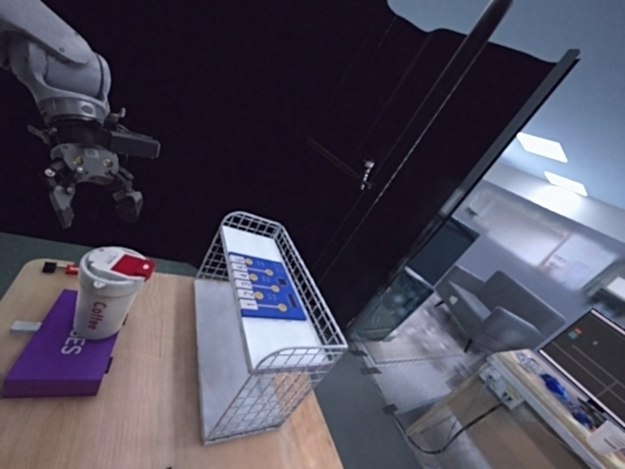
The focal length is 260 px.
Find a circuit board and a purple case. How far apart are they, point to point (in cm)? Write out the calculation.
Circuit board: pixel (276, 299), depth ≈ 51.4 cm
Purple case: pixel (52, 374), depth ≈ 37.4 cm
Offset in the image plane ≈ 31.7 cm
Depth offset = 51.4 - 37.4 = 14.0 cm
Distance = sqrt(offset in the image plane^2 + depth offset^2) = sqrt(31.7^2 + 14.0^2) = 34.7 cm
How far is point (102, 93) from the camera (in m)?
0.43
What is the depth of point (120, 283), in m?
0.39
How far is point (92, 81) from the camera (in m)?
0.41
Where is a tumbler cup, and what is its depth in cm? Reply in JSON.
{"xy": [99, 315], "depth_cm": 41.1}
